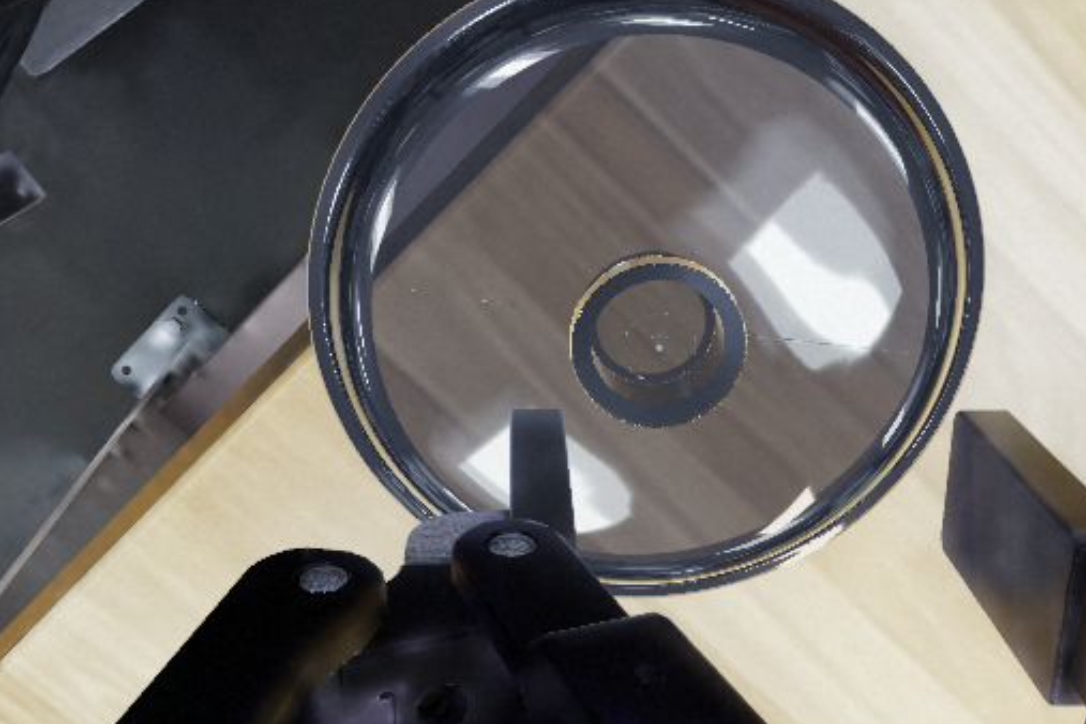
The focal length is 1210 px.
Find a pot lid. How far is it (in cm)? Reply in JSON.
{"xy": [575, 258], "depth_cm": 20.7}
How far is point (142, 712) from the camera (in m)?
0.10
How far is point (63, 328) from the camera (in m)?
1.02
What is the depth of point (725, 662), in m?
0.25
